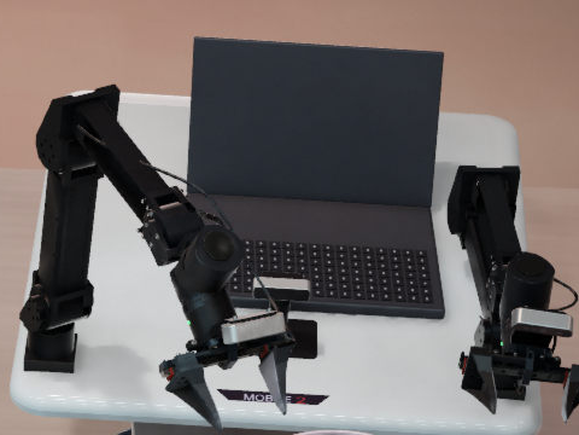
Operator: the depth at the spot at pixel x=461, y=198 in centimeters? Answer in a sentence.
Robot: From the viewpoint of this photo, the spot at pixel x=461, y=198 is 383 cm away.
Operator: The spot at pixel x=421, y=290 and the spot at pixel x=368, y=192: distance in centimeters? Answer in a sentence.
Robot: A straight line from the spot at pixel x=421, y=290 to the spot at pixel x=368, y=192 would be 23 cm long.
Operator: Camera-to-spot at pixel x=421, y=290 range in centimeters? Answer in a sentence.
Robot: Looking through the camera, the spot at pixel x=421, y=290 is about 386 cm away.
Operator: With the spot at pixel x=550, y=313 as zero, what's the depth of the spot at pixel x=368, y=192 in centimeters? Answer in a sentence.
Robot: From the camera, the spot at pixel x=368, y=192 is more distant than the spot at pixel x=550, y=313 by 59 cm.
